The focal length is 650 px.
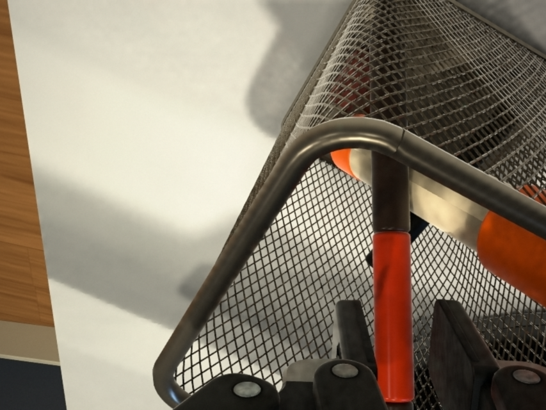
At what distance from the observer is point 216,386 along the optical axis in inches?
4.65

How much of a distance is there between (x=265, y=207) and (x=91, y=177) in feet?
0.545

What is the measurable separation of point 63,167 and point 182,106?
62 mm

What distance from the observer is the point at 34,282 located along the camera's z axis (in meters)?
1.466

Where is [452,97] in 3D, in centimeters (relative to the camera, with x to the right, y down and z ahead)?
(5.9, -3.5, 21.2)

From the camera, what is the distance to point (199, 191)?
10.19 inches

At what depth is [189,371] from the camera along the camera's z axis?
337 millimetres

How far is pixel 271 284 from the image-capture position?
11.25 inches

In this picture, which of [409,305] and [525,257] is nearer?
[525,257]

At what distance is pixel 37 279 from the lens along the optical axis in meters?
1.457

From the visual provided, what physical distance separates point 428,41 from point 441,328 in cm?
6.9

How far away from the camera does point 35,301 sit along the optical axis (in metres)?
1.508

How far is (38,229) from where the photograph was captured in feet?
4.437

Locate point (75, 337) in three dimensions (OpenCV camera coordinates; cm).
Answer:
(-10.1, 6.8, 33.5)

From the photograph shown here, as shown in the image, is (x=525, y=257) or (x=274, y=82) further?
(x=274, y=82)

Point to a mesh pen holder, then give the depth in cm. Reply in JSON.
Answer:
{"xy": [438, 61], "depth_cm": 14.5}

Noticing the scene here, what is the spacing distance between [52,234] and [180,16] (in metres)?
0.125

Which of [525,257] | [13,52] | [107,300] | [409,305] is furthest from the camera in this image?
[13,52]
